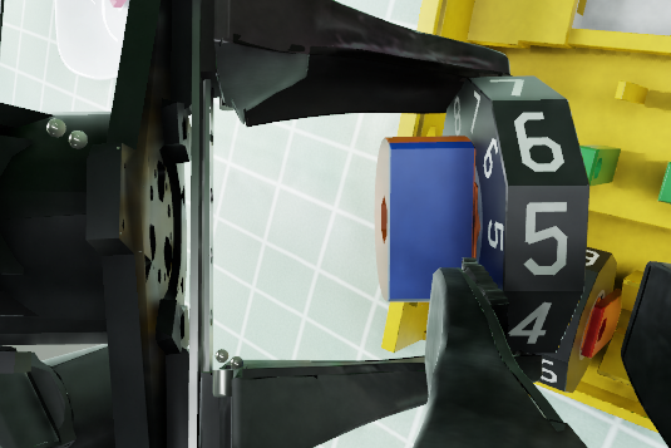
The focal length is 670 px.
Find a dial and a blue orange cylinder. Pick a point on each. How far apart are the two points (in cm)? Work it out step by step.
Dial: at (548, 201), depth ≈ 12.9 cm
Blue orange cylinder: at (423, 196), depth ≈ 15.2 cm
Difference in the image plane ≈ 1.9 cm
Depth difference = 15.2 - 12.9 = 2.3 cm
Distance = sqrt(difference in the image plane^2 + depth difference^2) = sqrt(1.9^2 + 2.3^2) = 3.0 cm
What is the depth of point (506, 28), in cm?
30.6
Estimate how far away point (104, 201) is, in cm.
12.6
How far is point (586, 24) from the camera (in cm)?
30.0
